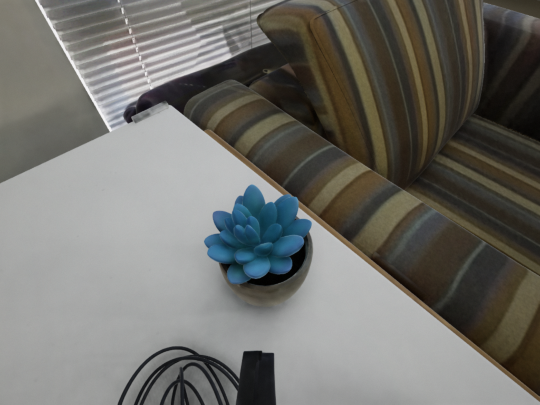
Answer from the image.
Operator: Which one is closer to the lens, pixel (x=241, y=312) or the black whisk near (x=167, y=364), in this image? Reply in plain English.
Robot: The black whisk near (x=167, y=364), it seems.
Operator: quick q: pixel (x=219, y=381) under 0.34 m from the cam? Write 1 for yes and 0 for no.
Robot: 1
Operator: How far away from the viewer does the blue succulent near (x=278, y=267) sit? Use metres. Reply in plain English.
Robot: Around 0.15 m.
